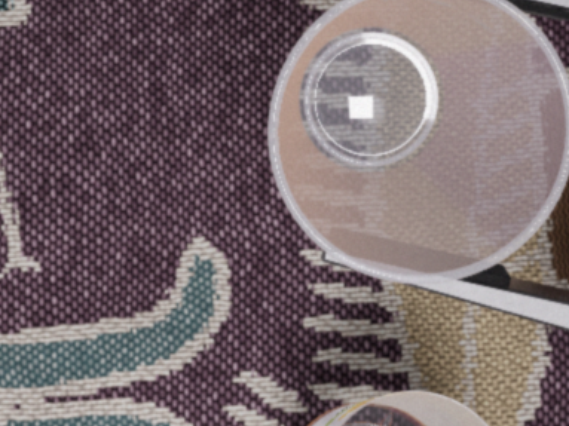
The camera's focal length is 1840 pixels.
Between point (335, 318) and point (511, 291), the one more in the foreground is point (511, 291).
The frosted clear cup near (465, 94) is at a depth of 59.1 cm.
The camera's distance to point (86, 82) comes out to 66.6 cm.
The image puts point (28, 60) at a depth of 66.5 cm.
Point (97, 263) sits 65.7 cm from the camera.
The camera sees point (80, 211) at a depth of 65.9 cm.
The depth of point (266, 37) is 67.5 cm.
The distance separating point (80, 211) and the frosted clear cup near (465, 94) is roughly 15.2 cm.
